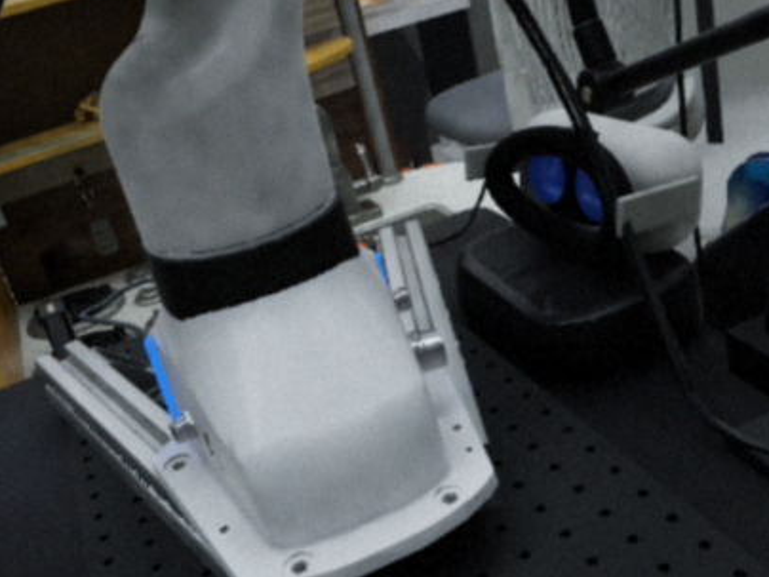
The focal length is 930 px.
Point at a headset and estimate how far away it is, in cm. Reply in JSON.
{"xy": [650, 179], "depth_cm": 63.8}
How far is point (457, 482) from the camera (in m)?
0.475
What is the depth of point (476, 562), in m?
0.495
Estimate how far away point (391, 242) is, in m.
0.795
